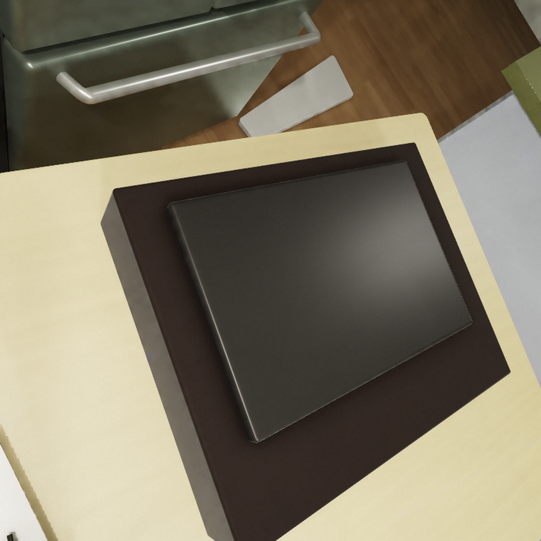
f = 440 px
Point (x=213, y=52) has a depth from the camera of one thousand seventy-one millimetres.
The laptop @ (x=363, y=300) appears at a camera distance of four hundred eighty-nine millimetres.
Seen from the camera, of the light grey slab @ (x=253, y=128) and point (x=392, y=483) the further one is the light grey slab @ (x=253, y=128).
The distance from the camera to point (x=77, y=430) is four hundred twenty-five millimetres.
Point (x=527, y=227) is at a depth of one thousand one hundred ninety-three millimetres.
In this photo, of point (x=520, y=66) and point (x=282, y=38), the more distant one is point (x=282, y=38).
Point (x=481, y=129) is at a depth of one thousand one hundred fifty-six millimetres.
